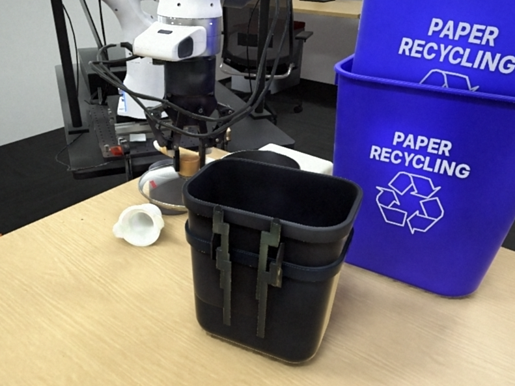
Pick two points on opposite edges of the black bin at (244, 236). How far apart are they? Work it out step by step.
True size ≈ 16.9 cm
Edge pixels: (188, 226), (339, 255)
Apparent size = √((339 − 188)² + (255 − 226)²) = 154 px
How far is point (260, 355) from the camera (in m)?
0.591
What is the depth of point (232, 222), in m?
0.479
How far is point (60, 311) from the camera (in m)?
0.663
